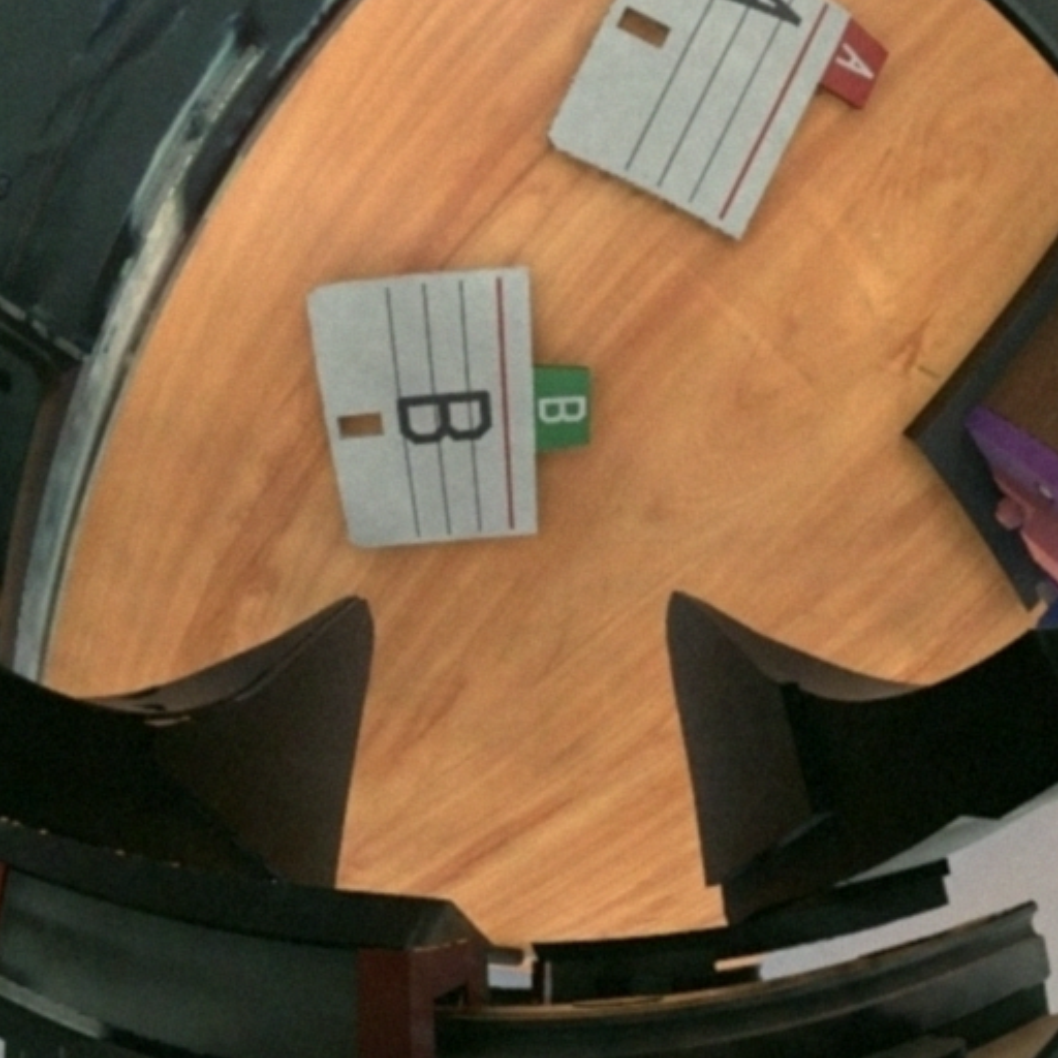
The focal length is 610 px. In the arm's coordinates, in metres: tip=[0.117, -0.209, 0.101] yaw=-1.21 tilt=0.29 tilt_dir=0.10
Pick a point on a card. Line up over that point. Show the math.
Card: at (747, 29)
Where the gripper would land: (501, 488)
Error right in the image ≈ 0.067 m
Error up in the image ≈ 0.141 m
Image right, in the arm's axes = (cos(yaw), sin(yaw)) = (cos(-1.21), sin(-1.21)) = (0.353, -0.936)
Image up, in the arm's axes = (-sin(yaw), cos(yaw)) = (0.936, 0.353)
Move = error right * image right + error up * image up = 0.067 * (0.353, -0.936) + 0.141 * (0.936, 0.353) = (0.156, -0.013) m
New position = tip + move = (0.117, -0.209) + (0.156, -0.013) = (0.273, -0.222) m
Length of the move = sqrt(0.156^2 + (-0.013)^2) = 0.157 m
Lined up before the move (within 0.02 m)? 0.157 >= 0.02, so no
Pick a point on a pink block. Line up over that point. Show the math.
Pink block: at (1054, 536)
Where the gripper would land: (501, 488)
Error right in the image ≈ 0.183 m
Error up in the image ≈ 0.005 m, ignoring height (the point only appears below the landing spot because of the viewpoint)
Image right, in the arm's axes = (cos(yaw), sin(yaw)) = (cos(-1.21), sin(-1.21)) = (0.353, -0.936)
Image up, in the arm's axes = (-sin(yaw), cos(yaw)) = (0.936, 0.353)
Move = error right * image right + error up * image up = 0.183 * (0.353, -0.936) + 0.005 * (0.936, 0.353) = (0.069, -0.170) m
New position = tip + move = (0.117, -0.209) + (0.069, -0.170) = (0.186, -0.379) m
Length of the move = sqrt(0.069^2 + (-0.170)^2) = 0.183 m
Lined up before the move (within 0.02 m)? 0.183 >= 0.02, so no
